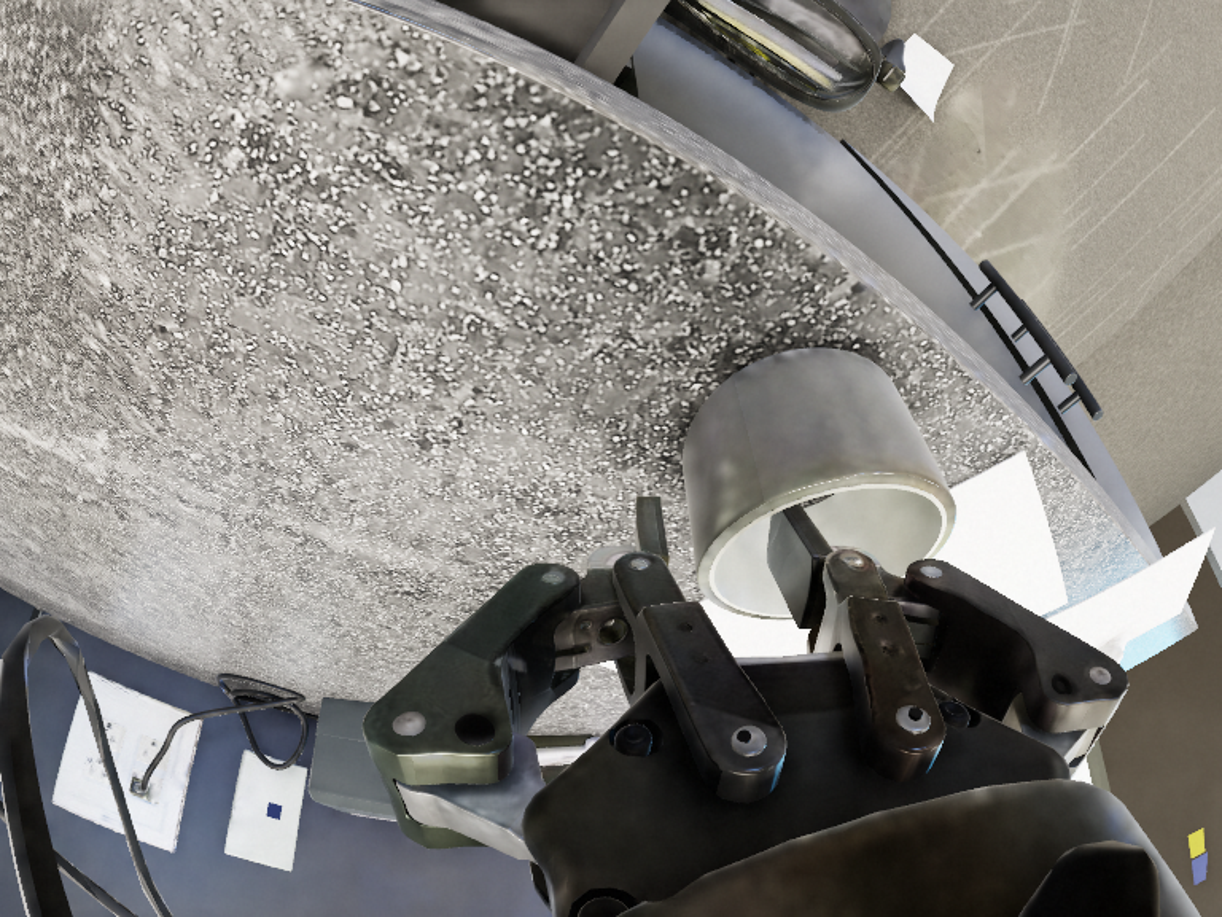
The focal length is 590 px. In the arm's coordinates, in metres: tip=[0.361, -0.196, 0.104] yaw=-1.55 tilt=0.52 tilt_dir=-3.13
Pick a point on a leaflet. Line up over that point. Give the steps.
Leaflet: at (1103, 612)
Where the gripper would land: (700, 430)
Error right in the image: about 0.365 m
Error up in the image: about -0.194 m
Image right, in the arm's axes = (cos(yaw), sin(yaw)) = (cos(-1.55), sin(-1.55)) = (0.021, -1.000)
Image up, in the arm's axes = (-sin(yaw), cos(yaw)) = (1.000, 0.021)
Move = error right * image right + error up * image up = 0.365 * (0.021, -1.000) + (-0.194) * (1.000, 0.021) = (-0.186, -0.369) m
Goal = tip + move = (0.361, -0.196) + (-0.186, -0.369) = (0.175, -0.565) m
Length of the move = sqrt((-0.186)^2 + (-0.369)^2) = 0.413 m
Lined up already (within 0.02 m)? 0.413 >= 0.02, so no
